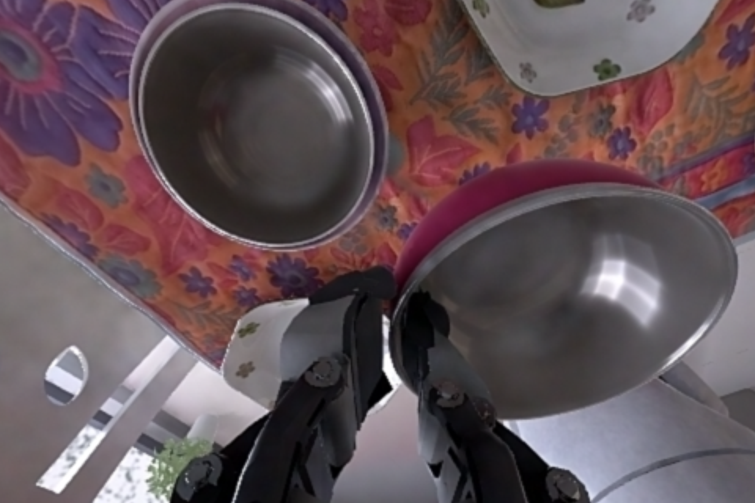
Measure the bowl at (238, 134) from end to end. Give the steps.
Real size ~ 12.1 cm
Edge pixels: (181, 200), (332, 48)
Size in pixels = sqrt((332 - 181)**2 + (200 - 48)**2) = 214 px
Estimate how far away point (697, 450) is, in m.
0.270
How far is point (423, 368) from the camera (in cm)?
9.5
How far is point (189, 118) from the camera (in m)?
0.188
